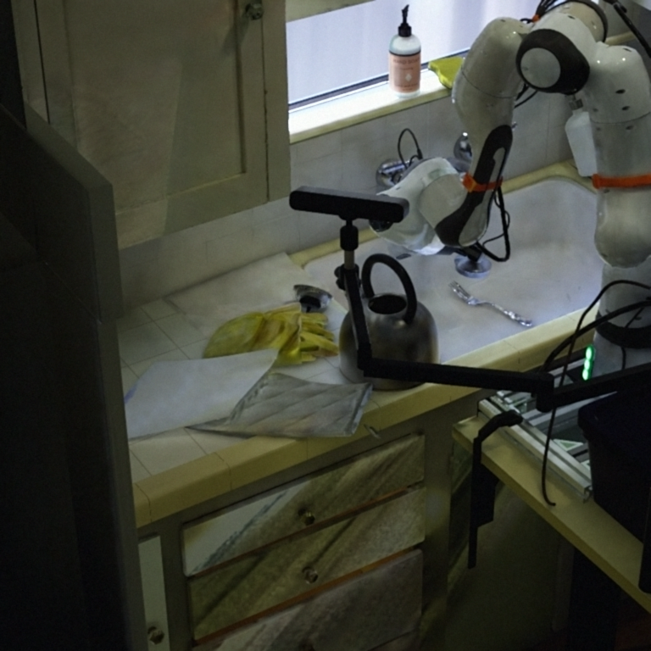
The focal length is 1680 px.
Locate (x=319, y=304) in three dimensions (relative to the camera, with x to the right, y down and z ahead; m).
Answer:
(-0.012, -0.041, 3.309)

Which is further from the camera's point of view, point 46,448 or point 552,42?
point 552,42

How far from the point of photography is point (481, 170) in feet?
9.519

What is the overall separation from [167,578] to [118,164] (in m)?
0.746

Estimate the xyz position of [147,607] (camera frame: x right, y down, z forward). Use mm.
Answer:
(-317, 500, 2990)

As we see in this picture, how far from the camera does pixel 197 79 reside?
9.224 ft

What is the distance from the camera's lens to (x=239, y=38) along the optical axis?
280.9cm

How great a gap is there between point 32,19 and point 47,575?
1293 millimetres

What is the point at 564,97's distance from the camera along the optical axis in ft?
12.062

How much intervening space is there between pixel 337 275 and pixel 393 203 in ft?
2.493

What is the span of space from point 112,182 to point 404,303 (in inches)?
26.21

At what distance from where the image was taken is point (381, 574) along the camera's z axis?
3272 mm

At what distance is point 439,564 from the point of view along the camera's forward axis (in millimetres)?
3398

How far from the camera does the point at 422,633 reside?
11.421 ft

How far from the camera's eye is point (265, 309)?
3.337 m

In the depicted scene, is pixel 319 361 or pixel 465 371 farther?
pixel 319 361

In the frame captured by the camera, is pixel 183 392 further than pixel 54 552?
Yes

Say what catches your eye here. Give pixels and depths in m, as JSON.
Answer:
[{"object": "yellow gloves", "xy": [303, 330], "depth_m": 3.225}, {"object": "soap bottle", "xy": [406, 77], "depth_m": 3.483}, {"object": "white sheet", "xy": [199, 380], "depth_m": 3.119}, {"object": "steel strainer", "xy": [314, 301], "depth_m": 3.303}]
